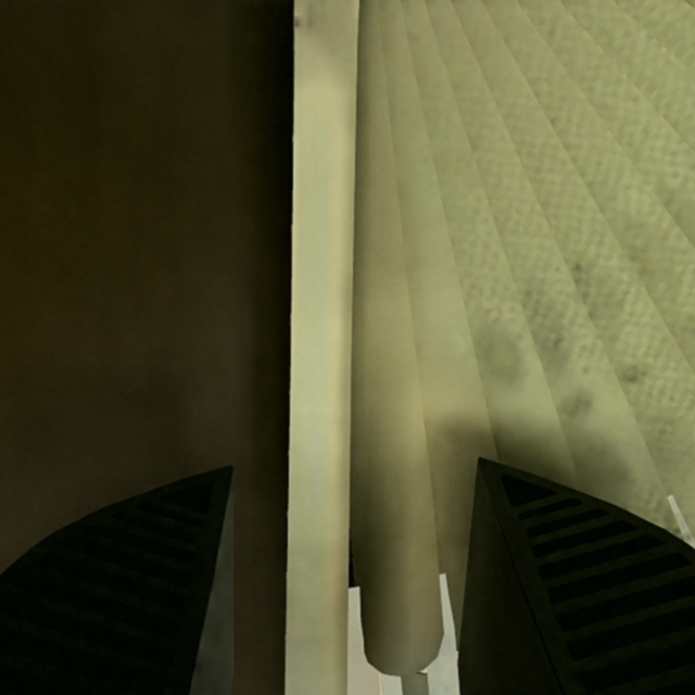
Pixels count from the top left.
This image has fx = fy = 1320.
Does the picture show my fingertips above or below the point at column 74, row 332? below
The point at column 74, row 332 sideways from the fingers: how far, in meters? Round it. left 0.03 m
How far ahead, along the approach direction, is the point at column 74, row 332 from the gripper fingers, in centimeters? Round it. ~4 cm
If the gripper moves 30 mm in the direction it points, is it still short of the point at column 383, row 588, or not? no
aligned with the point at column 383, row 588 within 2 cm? yes
